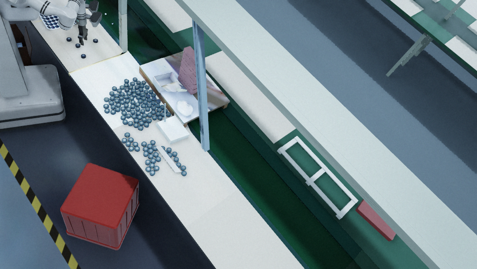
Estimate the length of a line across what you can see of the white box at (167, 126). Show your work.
Actual size: about 12.9 cm
Edge pixels: (160, 132), (177, 119)
Apparent size = sqrt((177 - 160)^2 + (132 - 119)^2) = 21 px
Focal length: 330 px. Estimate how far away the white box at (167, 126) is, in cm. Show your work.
Distance from the camera = focal length * actual size / apparent size = 330 * 12.9 / 21 = 202.7 cm
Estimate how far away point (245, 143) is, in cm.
209.3
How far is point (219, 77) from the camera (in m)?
2.323
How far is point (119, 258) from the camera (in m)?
2.213
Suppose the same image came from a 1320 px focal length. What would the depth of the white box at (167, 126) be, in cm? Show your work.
Distance from the camera = focal length * actual size / apparent size = 1320 * 12.9 / 21 = 810.9 cm
